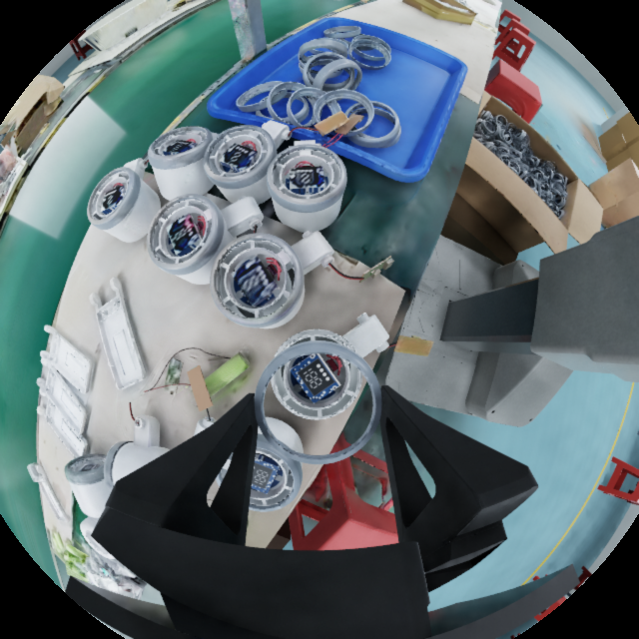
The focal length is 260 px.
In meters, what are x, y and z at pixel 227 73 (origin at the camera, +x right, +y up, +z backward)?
(-0.130, 0.347, -0.227)

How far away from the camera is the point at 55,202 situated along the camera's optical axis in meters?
0.214

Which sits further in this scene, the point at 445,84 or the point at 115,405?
the point at 445,84

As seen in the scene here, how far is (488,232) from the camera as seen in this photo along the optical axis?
81.1 cm

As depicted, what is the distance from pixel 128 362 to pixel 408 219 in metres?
0.294

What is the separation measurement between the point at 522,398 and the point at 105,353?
837 mm

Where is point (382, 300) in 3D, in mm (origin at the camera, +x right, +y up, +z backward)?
(51, 16, -203)

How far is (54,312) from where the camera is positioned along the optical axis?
20.4 cm

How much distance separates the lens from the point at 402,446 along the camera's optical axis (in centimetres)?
9.4

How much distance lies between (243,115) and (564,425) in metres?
1.869

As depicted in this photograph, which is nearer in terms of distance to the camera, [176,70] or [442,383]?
[176,70]

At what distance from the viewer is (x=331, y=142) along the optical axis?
0.192m

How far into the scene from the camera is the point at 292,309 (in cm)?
15.4

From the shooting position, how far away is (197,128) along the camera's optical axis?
0.168 meters

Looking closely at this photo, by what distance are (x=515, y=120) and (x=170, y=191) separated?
1.186 metres

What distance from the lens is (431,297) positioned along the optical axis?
2.238 ft

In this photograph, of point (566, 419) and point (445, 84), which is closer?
point (445, 84)
